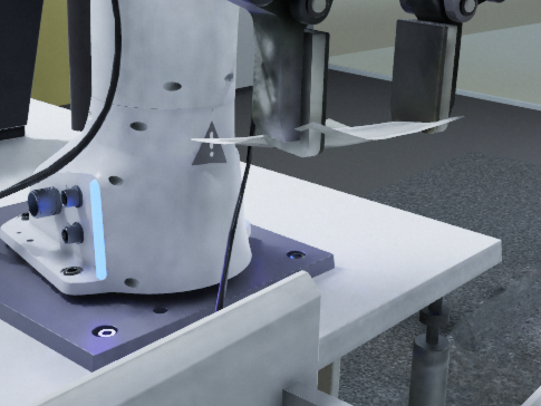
Which has the larger distance to the camera, point x=125, y=157 or point x=446, y=99?
(A) point x=446, y=99 (B) point x=125, y=157
=> (B) point x=125, y=157
How distant is point x=11, y=279 from the tea bag at pixel x=345, y=138?
(A) 129 mm (B) 1013 mm (C) 510 mm (D) 257 mm
=> (C) 510 mm
Say the depth of the tea bag at pixel x=345, y=138.
(A) 479 mm (B) 254 mm
=> (B) 254 mm
Straight-line distance, point x=125, y=157 to point x=28, y=286?
(A) 132 mm (B) 275 mm
=> (A) 132 mm
Distance of point x=513, y=353 from the lens?
(A) 1197 mm (B) 2120 mm (C) 3753 mm (D) 6643 mm
=> (B) 2120 mm
For this image, is the camera closer to point x=11, y=279 or not, when compared with point x=279, y=47?
(A) No (B) Yes
=> (A) No
Work out how far point x=145, y=242 is from the camera's viewpoint.
(A) 660 mm (B) 329 mm (C) 163 mm
=> (A) 660 mm
